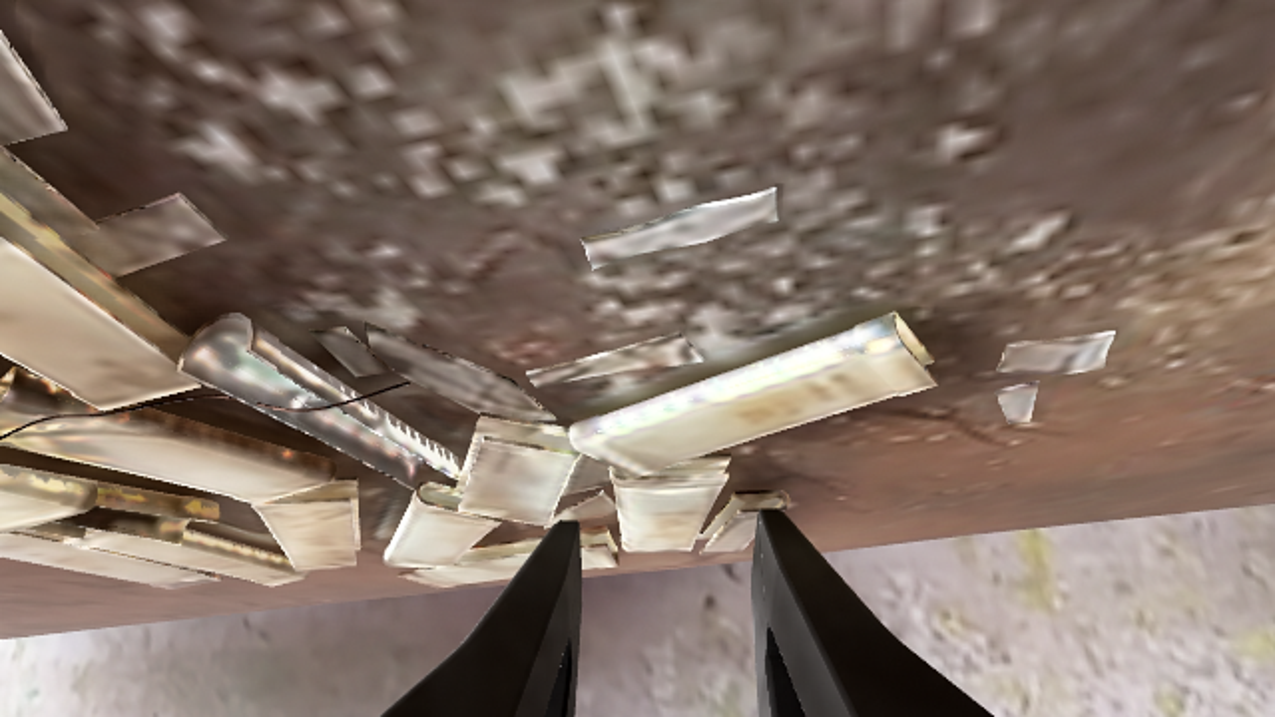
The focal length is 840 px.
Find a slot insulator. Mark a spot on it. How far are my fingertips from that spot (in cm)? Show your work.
Where the fingertips would meet: at (666, 550), depth ≈ 11.4 cm
Slot insulator: at (744, 415), depth ≈ 9.0 cm
Ahead = object depth - fingertip depth = 9.0 - 11.4 = -2.4 cm
Right of the fingertips ≈ 0.7 cm
Down from the fingertips ≈ -2.0 cm
Total distance = √(ahead² + right² + down²) = √((-2.4)² + 0.7² + (-2.0)²) = 3.2 cm
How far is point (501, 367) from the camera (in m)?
0.09
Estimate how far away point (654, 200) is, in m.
0.06
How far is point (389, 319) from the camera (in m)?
0.08
